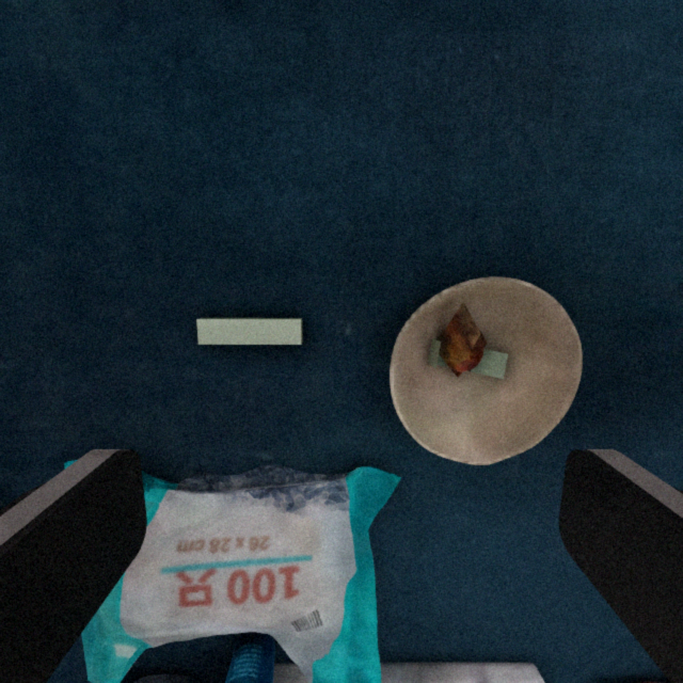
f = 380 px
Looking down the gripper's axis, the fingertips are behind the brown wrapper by 7 inches.
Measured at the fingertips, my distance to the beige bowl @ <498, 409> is 8 inches.
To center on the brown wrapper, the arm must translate right.
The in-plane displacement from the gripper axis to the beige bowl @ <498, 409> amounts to 4 inches to the right and 2 inches down.
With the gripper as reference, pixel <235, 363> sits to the left.
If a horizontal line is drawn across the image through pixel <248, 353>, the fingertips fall below it.
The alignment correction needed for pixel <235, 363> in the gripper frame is 3 inches to the left and 1 inch down.
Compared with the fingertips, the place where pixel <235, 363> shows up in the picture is higher.
